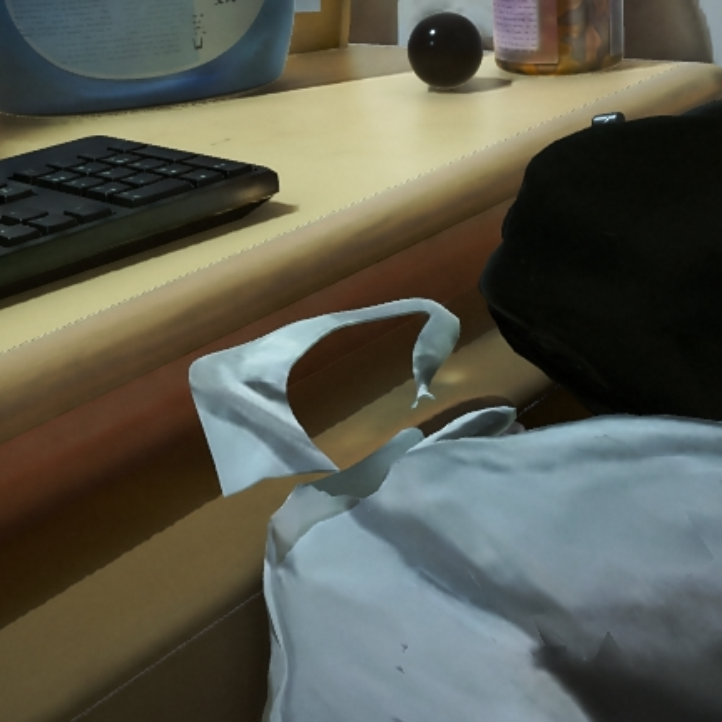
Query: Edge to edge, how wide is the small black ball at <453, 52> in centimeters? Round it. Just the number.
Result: 5
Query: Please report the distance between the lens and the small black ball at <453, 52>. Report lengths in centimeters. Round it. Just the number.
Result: 95
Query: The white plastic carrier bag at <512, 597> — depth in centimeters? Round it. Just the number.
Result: 46
